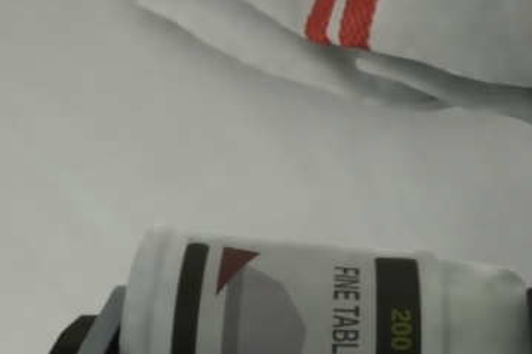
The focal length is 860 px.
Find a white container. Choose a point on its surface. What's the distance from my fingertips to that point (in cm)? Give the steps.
Where the fingertips would meet: at (342, 312), depth ≈ 16.4 cm
White container: at (375, 329), depth ≈ 14.2 cm
Ahead = object depth − fingertip depth = 14.2 − 16.4 = -2.2 cm
Right of the fingertips ≈ 0.7 cm
Down from the fingertips ≈ -0.1 cm
Straight-line distance = √(ahead² + right² + down²) = √((-2.2)² + 0.7² + (-0.1)²) = 2.3 cm
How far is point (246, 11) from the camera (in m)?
0.23
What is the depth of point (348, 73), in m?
0.22
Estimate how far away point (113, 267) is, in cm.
29.6
